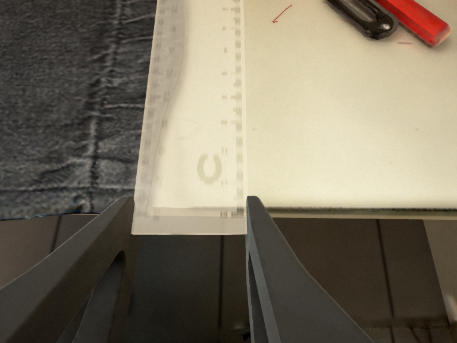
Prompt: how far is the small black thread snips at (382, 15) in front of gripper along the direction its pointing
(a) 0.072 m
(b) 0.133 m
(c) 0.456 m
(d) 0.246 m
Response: (b) 0.133 m

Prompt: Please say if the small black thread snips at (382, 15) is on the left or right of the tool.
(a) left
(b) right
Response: (b) right

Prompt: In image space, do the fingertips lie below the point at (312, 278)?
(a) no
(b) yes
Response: (a) no

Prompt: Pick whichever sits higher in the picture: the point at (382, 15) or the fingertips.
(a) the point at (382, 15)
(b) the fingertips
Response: (a) the point at (382, 15)

